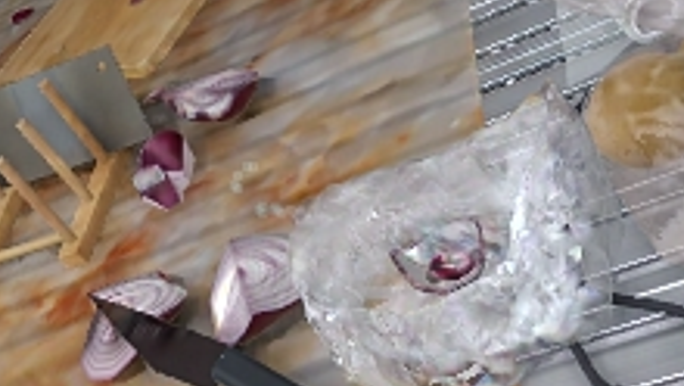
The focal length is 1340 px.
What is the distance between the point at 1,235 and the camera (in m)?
1.09

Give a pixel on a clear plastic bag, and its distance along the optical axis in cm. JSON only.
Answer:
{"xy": [530, 188], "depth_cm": 68.1}

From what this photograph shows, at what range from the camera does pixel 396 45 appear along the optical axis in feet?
3.25

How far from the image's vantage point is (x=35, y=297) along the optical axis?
39.69 inches

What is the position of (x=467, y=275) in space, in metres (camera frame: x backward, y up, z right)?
(-0.734, -0.044, 0.067)

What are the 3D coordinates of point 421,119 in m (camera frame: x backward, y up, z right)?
(-0.909, 0.049, 0.053)

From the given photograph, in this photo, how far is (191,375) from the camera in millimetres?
797

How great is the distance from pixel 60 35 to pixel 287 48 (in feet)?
1.06

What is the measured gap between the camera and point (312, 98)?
1.00 metres

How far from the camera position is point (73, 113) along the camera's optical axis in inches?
40.81

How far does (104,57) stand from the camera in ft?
3.38

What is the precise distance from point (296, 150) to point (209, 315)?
14.8cm

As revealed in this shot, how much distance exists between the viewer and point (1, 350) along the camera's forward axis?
38.64 inches
